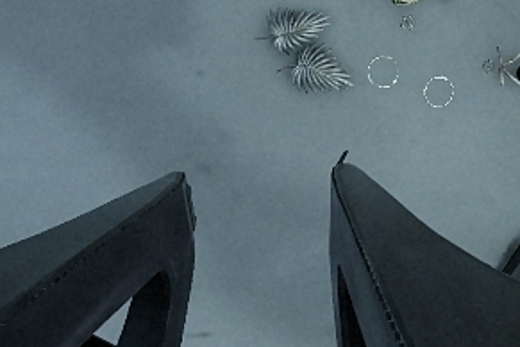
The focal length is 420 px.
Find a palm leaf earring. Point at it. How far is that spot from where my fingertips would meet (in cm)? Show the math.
Where the fingertips would meet: at (261, 196), depth ≈ 7.6 cm
Palm leaf earring: at (306, 24), depth ≈ 24.5 cm
Forward = object depth - fingertip depth = 24.5 - 7.6 = 16.9 cm
Right of the fingertips ≈ 0.6 cm
Down from the fingertips ≈ -7.8 cm
Straight-line distance = √(forward² + right² + down²) = √(16.9² + 0.6² + (-7.8)²) = 18.6 cm
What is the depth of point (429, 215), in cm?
28.2
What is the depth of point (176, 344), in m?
0.061
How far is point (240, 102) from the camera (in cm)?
26.1
